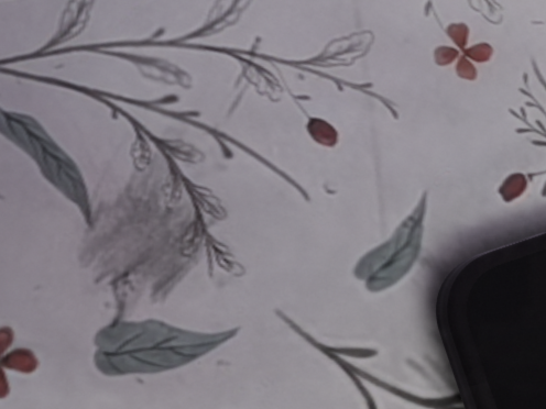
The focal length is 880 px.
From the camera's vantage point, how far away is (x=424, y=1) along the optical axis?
0.728ft

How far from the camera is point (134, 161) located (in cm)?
20.6

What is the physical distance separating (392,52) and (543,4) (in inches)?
1.69

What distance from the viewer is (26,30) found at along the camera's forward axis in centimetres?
20.6

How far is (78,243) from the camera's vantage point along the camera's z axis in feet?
0.66

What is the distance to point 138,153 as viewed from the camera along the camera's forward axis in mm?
206

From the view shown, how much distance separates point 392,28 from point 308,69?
24 mm

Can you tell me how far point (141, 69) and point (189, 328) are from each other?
0.06 m

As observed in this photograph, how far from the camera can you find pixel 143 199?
0.672 ft

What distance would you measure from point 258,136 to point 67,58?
0.157ft

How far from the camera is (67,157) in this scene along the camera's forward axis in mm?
204

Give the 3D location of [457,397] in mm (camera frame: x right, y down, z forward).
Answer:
(44, 46, 209)

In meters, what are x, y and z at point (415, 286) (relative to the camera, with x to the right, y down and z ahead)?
(0.034, 0.020, 0.211)

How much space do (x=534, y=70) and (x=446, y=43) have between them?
0.02 meters

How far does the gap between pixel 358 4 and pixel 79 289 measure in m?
0.10

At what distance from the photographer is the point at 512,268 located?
20.2 centimetres

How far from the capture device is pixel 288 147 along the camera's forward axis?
0.21 meters

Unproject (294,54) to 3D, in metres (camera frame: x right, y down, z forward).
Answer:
(0.005, -0.037, 0.215)
